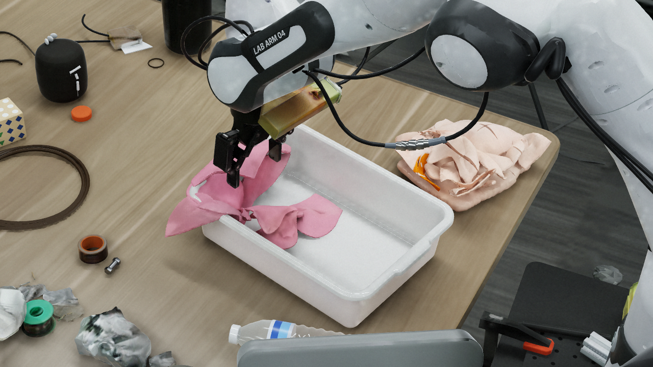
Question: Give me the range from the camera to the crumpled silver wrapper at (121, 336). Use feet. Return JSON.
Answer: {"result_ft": 4.9}

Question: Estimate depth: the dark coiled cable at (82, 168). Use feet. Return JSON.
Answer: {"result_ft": 6.0}

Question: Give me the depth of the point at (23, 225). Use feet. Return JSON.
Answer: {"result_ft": 5.6}

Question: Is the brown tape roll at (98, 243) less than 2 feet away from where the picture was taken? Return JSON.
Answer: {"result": false}

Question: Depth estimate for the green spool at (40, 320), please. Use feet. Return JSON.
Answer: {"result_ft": 5.0}

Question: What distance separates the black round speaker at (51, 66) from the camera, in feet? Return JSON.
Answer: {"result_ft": 6.3}

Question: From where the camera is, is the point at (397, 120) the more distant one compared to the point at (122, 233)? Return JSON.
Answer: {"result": true}

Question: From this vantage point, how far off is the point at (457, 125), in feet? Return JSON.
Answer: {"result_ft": 6.2}

